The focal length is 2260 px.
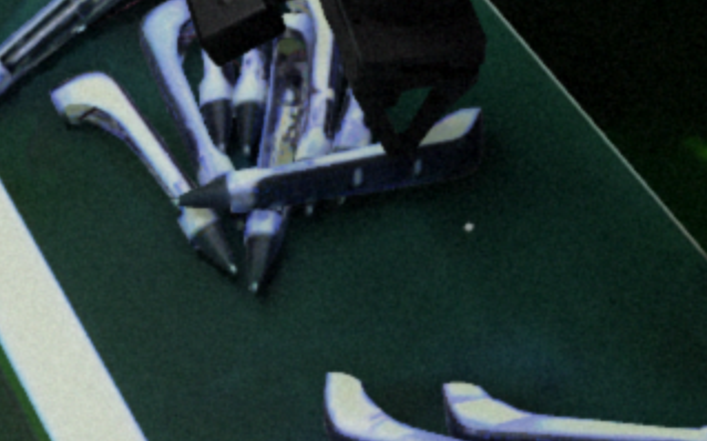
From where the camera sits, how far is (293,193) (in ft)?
4.056

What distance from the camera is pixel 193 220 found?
1.243m

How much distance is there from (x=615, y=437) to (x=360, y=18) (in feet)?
0.805

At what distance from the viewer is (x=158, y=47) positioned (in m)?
1.324

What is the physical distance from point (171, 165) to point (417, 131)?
15.0 cm

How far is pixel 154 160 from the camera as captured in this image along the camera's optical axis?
4.175 ft

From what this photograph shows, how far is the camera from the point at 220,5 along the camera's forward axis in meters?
1.136

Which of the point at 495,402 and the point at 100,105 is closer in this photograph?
the point at 495,402

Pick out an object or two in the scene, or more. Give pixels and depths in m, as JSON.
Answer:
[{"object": "pen housing", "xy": [453, 145], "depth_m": 1.239}]

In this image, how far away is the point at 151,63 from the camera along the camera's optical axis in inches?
52.14

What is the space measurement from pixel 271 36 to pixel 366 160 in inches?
4.92

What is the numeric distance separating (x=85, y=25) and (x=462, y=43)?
316 mm

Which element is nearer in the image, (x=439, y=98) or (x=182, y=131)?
(x=439, y=98)

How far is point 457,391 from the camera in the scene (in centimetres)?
114.1

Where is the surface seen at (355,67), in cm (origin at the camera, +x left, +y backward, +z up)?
(-0.1, -114.8, 7.8)

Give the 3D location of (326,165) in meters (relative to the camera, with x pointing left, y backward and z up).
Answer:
(0.014, -1.234, 0.030)

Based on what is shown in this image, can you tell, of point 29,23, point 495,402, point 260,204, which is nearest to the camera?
point 495,402

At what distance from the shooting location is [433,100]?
3.904ft
